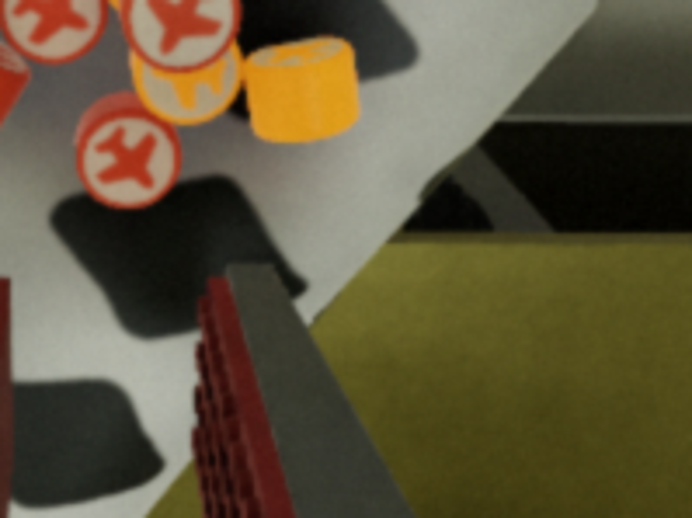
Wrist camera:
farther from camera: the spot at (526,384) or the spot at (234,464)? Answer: spot at (526,384)
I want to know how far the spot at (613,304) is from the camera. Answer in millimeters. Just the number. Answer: 448
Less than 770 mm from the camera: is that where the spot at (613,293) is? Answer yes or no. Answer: yes
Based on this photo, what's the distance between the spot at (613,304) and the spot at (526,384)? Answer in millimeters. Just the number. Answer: 40
